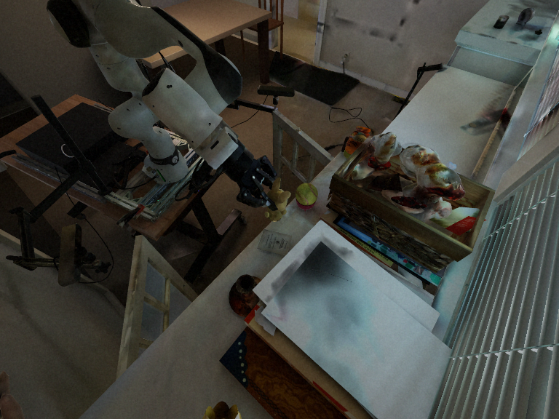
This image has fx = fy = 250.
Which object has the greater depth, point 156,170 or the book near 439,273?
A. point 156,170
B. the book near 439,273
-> A
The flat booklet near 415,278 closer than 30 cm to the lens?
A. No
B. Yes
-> A
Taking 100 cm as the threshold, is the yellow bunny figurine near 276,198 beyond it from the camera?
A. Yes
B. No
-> B
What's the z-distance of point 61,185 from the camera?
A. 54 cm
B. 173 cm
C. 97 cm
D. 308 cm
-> C
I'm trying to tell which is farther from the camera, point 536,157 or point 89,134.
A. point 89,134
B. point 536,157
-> A
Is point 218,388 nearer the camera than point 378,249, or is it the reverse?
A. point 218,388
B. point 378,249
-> A
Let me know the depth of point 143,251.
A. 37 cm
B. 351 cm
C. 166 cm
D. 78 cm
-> D
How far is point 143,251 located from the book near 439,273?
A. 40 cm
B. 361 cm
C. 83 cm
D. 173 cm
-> C
